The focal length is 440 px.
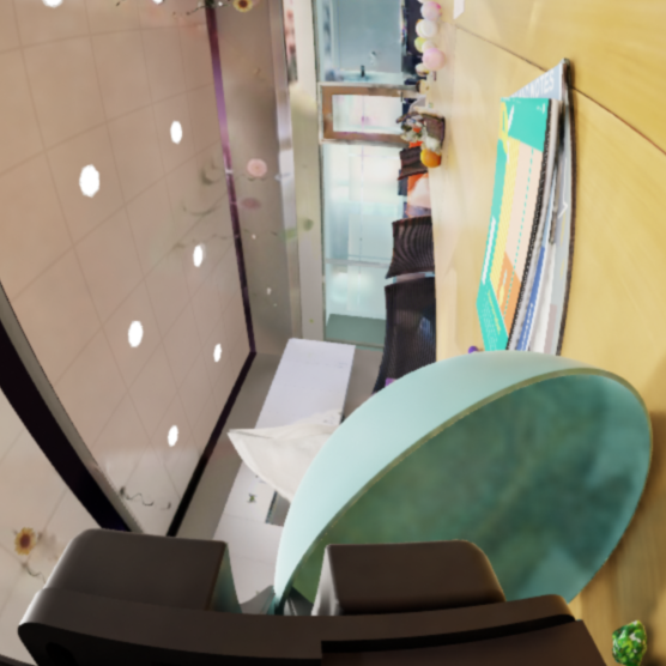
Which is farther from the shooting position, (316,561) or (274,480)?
(274,480)

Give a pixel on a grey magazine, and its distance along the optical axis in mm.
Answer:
(548, 334), 319 mm

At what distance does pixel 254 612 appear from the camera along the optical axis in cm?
8.7

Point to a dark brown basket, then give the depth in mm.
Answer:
[437,120], 1234 mm

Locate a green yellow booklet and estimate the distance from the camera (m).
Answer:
(519,163), 0.374 m

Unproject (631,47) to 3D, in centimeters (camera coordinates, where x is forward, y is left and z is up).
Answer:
(17.6, -17.6, 16.6)

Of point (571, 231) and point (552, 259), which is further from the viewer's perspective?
point (552, 259)

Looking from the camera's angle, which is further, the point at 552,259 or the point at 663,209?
the point at 552,259

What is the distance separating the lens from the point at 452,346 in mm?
865

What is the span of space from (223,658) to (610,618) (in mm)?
218

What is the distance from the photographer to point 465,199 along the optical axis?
32.94 inches

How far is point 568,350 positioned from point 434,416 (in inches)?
9.03

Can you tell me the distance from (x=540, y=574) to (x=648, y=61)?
28.0cm

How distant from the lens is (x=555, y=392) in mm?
177

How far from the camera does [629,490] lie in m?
0.16

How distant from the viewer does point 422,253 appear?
198.6cm

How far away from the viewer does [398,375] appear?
4.383 feet

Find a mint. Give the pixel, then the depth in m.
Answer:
[627,635], 0.118 m

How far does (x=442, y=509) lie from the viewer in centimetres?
21.0

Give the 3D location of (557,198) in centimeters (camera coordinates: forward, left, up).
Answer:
(30.3, -17.6, 10.7)

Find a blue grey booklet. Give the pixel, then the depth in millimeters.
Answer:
(552, 85), 287 millimeters

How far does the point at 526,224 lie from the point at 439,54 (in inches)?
44.41
